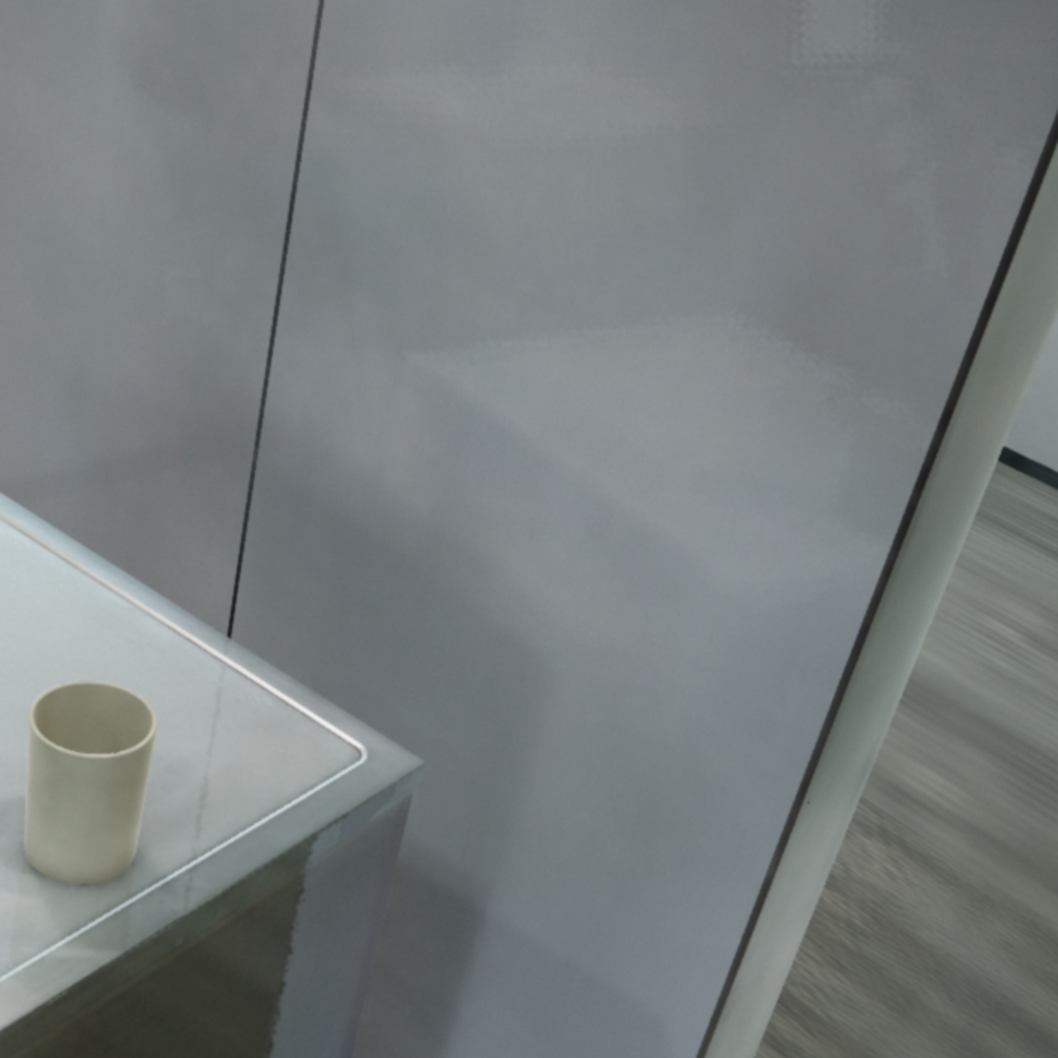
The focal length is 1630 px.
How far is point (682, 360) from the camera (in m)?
1.26
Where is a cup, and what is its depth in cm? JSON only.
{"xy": [114, 726], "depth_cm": 111.2}
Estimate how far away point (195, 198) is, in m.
1.67
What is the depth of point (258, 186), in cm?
159.3
